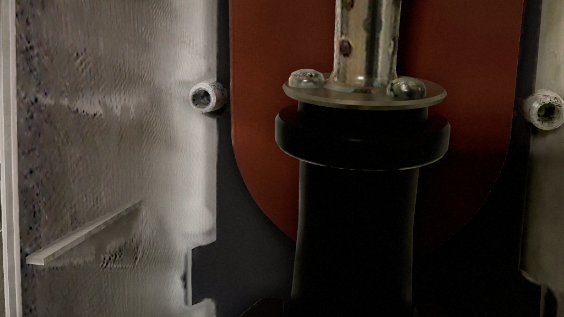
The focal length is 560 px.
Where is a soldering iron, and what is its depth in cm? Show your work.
Position in the image: (359, 200)
Edge pixels: (297, 158), (440, 158)
Span in pixels = 440 − 297 = 143 px
Actual span ≈ 2.0 cm
Depth = focal length × actual span / span in pixels = 560 × 2.0 / 143 = 7.8 cm
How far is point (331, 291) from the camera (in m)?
0.09
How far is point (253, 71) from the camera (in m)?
0.12
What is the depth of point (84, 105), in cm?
10.0
